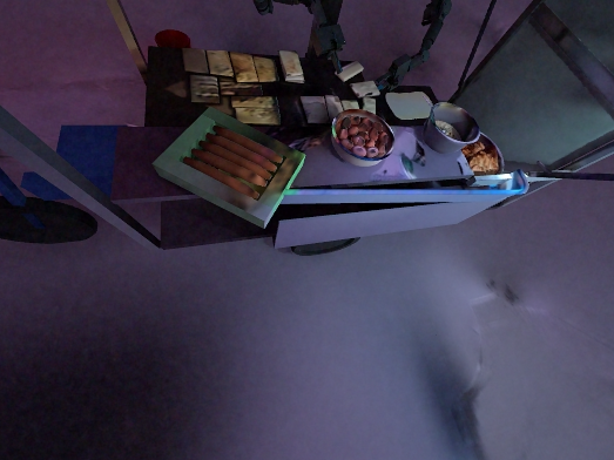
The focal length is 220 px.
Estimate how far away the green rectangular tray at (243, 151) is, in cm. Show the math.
Real size ~ 38.3 cm
Edges: (178, 137), (283, 191)
Size in pixels = sqrt((283 - 178)**2 + (191 - 137)**2) = 118 px
Depth = focal length * real size / size in pixels = 220 * 38.3 / 118 = 71.4 cm
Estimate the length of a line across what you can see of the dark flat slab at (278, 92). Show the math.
Real size ~ 93.6 cm
Edges: (146, 86), (356, 96)
Size in pixels = sqrt((356 - 146)**2 + (96 - 86)**2) = 210 px
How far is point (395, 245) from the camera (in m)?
2.072
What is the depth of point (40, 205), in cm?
121.8
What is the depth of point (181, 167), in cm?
68.4
